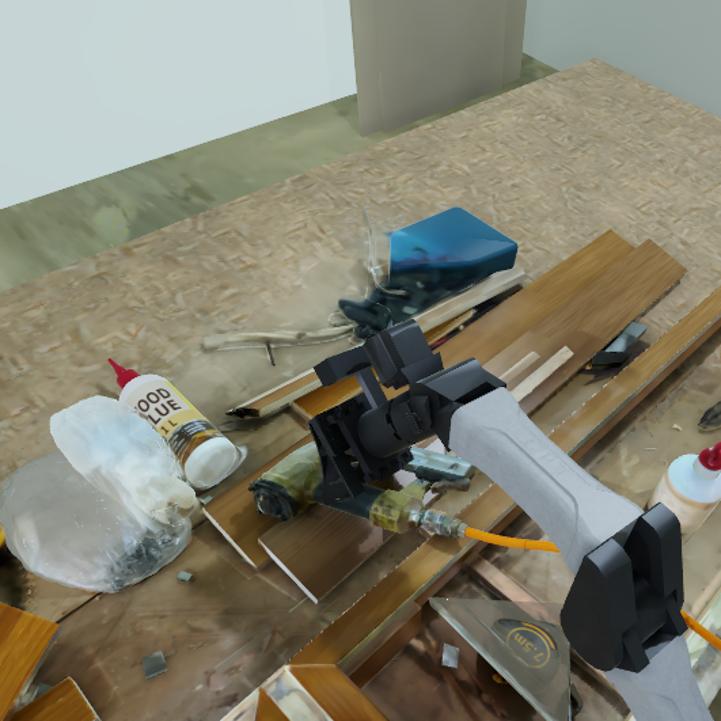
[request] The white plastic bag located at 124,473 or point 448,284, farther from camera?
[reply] point 448,284
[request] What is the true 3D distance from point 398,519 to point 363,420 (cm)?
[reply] 12.1
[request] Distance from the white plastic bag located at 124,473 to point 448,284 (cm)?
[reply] 65.6
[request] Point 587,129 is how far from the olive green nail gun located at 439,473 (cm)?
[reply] 128.0
